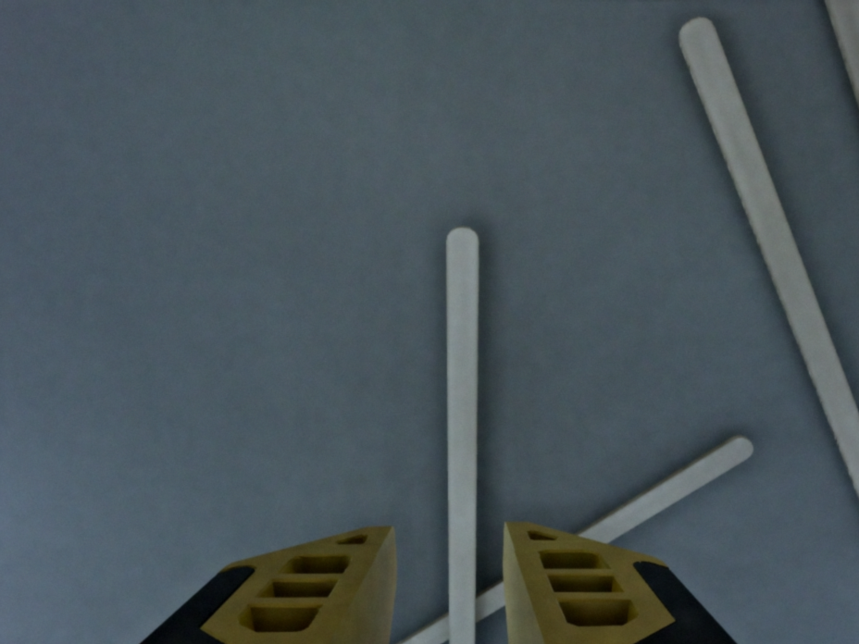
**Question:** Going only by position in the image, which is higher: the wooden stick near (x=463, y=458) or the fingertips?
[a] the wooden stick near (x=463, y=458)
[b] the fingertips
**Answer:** a

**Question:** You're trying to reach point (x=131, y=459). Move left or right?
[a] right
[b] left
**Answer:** b

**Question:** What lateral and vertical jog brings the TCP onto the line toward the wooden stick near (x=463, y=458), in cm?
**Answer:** Right: 0.2 cm and up: 1.4 cm.

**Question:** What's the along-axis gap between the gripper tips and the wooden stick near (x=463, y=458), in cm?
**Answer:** 1.5 cm.

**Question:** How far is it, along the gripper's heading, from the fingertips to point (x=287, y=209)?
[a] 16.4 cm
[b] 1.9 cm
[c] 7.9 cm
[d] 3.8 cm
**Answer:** b

